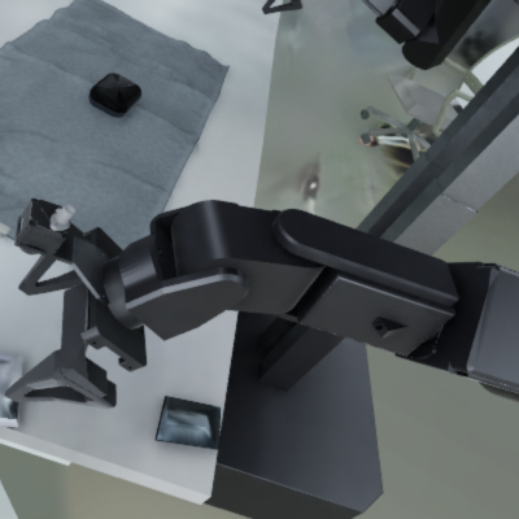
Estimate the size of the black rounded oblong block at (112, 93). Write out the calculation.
Physical size: about 6.8 cm
Opposite edges: (95, 84), (134, 105)
Apparent size = sqrt((134 - 95)^2 + (105 - 84)^2) = 44 px
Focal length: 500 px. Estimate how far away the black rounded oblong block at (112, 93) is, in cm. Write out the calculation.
Distance = focal length * physical size / apparent size = 500 * 6.8 / 44 = 77.3 cm
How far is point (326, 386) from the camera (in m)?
1.293
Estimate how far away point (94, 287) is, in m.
0.344
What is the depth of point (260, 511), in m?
1.165
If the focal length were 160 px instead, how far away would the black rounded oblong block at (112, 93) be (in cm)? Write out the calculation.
Distance = focal length * physical size / apparent size = 160 * 6.8 / 44 = 24.7 cm
